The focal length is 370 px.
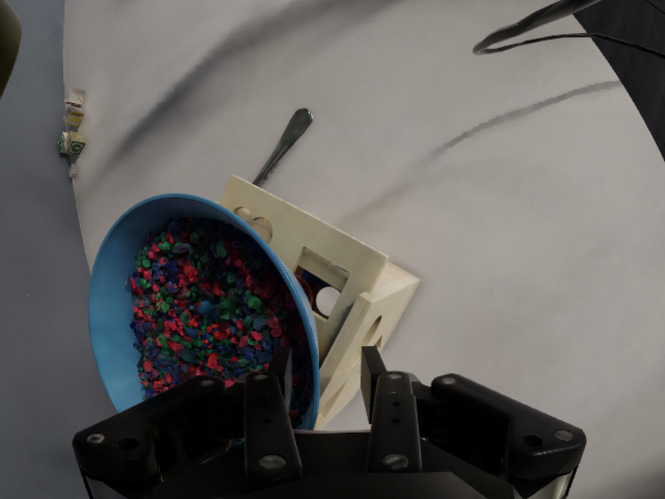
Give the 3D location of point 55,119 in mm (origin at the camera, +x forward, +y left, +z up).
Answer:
(583, 561, 273)

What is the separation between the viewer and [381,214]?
34.6 cm

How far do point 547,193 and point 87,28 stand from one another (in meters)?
0.900

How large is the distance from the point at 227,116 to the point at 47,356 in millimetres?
430

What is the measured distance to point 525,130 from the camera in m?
0.290

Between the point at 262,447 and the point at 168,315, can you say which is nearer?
the point at 262,447

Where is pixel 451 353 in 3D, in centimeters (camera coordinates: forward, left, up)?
(32.0, -10.9, -9.4)

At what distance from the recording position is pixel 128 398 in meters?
0.221

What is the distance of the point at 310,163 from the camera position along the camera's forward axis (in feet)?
1.234

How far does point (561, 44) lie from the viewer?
10.61 inches

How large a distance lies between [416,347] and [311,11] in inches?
15.09

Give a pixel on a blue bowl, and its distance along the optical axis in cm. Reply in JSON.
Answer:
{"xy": [115, 256], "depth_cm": 21.5}

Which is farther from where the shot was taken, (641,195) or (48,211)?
(48,211)

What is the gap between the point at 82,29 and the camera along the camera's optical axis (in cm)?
60.9

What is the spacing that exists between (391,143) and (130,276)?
25.3 centimetres

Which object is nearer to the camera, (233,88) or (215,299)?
(215,299)

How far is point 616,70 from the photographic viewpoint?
40.68 inches

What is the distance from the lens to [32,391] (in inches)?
14.80

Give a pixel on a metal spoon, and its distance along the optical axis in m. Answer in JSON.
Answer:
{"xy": [290, 137], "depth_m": 0.382}
